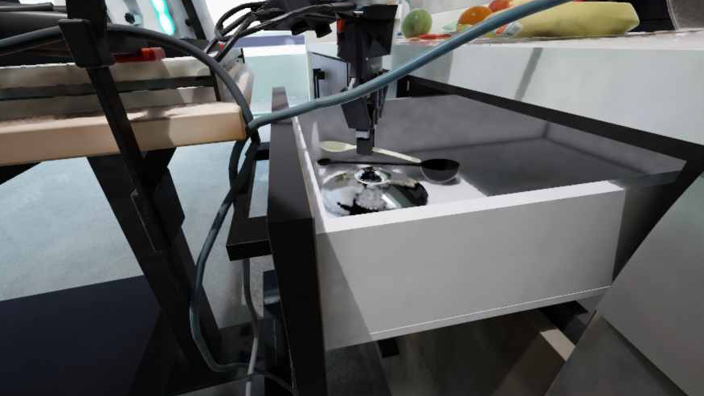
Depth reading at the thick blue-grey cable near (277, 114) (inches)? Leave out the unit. 8.6
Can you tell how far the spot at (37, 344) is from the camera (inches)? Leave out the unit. 23.0
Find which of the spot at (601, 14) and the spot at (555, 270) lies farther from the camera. spot at (601, 14)
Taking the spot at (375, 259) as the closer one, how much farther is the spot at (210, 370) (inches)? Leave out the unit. 22.2
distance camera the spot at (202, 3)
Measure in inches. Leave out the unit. 14.6
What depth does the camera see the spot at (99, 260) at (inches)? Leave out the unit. 47.3
